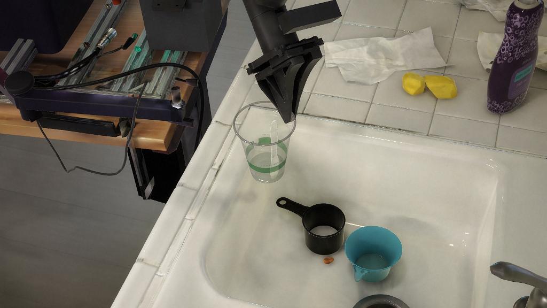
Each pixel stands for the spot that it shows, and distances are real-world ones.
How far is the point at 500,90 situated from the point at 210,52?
820mm

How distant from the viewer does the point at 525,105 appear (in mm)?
1322

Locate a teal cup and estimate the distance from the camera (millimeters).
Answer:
(372, 264), 1342 millimeters

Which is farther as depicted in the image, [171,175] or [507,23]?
[171,175]

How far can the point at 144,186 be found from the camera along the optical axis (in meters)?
1.671

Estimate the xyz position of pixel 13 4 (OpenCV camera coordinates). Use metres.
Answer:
(-0.585, -0.337, 1.702)

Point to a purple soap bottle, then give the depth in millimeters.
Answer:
[515,44], 1206 millimeters

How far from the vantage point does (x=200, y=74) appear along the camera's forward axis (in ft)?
5.892

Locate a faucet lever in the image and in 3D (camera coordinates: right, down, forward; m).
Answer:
(506, 270), at (0.243, 0.122, 0.792)

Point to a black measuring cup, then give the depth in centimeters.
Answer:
(318, 241), 133.7 centimeters

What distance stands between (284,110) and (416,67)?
1.231 ft

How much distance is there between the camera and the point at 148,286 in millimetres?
1101

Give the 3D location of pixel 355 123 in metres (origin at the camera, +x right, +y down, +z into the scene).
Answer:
(0.142, -0.053, 1.316)

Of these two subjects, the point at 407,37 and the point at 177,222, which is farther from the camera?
the point at 407,37

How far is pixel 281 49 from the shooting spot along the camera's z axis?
3.493 ft

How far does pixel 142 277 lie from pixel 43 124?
61.3cm

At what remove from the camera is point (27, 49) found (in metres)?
1.745

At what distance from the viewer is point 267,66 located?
1.142m

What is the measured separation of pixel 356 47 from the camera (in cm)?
144.5

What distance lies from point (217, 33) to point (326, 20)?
2.957 feet

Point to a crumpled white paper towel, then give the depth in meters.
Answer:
(374, 63), 1.418 meters

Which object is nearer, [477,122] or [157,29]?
[477,122]
